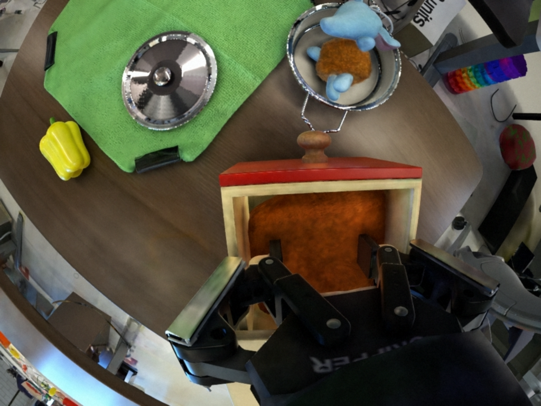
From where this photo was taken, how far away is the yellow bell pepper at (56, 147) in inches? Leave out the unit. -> 6.4
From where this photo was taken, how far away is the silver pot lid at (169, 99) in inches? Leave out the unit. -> 7.4
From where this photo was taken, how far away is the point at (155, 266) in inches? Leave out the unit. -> 9.4
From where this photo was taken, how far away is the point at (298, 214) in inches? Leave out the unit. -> 5.9
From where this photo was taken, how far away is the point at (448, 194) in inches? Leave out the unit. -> 8.7
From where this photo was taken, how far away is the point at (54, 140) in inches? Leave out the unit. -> 6.2
